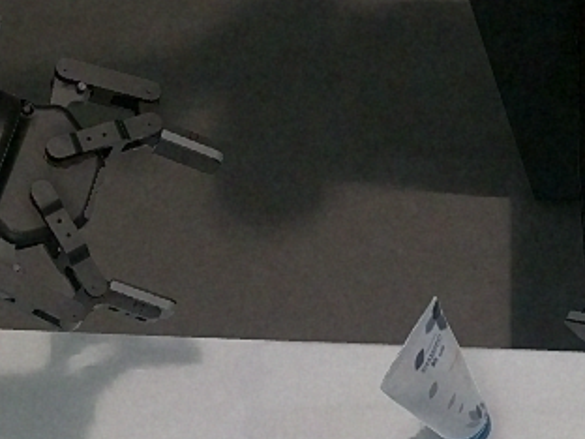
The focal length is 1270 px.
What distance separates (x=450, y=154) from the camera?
1808 mm

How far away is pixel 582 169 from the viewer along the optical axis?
1.108 meters

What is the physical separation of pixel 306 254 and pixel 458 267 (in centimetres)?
22.4

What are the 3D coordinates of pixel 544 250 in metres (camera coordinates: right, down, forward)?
(0.338, 0.041, 1.693)

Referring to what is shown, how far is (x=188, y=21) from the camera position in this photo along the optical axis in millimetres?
2084

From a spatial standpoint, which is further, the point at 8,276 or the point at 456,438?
the point at 456,438

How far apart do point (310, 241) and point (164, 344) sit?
906 mm

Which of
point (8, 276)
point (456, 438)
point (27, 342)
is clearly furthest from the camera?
point (27, 342)

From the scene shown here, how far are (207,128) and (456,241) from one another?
45.7 cm

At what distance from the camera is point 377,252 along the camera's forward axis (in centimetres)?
177.4

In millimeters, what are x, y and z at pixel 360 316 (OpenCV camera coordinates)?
(94, 133, 1736)

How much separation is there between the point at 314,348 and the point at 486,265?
0.866 meters

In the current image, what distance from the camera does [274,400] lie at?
0.872m

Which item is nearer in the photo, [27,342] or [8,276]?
[8,276]

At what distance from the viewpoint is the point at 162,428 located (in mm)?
890

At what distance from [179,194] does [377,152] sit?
312 millimetres

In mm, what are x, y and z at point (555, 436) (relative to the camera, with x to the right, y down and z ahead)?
(167, 137, 796)

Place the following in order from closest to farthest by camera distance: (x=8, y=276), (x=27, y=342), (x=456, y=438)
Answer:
(x=8, y=276) → (x=456, y=438) → (x=27, y=342)

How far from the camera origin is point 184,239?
1890mm

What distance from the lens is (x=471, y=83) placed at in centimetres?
185.3

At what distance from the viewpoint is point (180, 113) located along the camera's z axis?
2002mm

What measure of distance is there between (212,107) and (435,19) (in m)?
0.369
